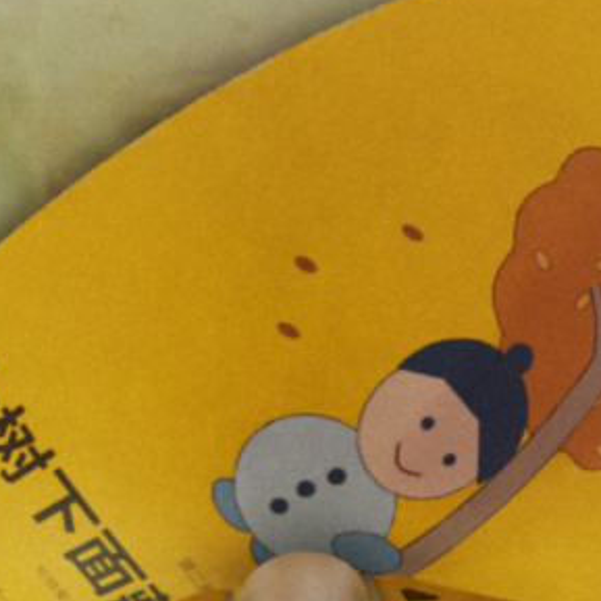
Looking through the camera, the spot at (44, 107) is about 94 millimetres away.
The spot at (446, 285) is at a depth of 87 millimetres.
The 3D distance between the spot at (109, 379) and the spot at (448, 514) comes to 68 millimetres.
The camera is separated from the spot at (518, 389) by 89 millimetres.
The camera's distance to the spot at (448, 514) comes out to 92 millimetres.
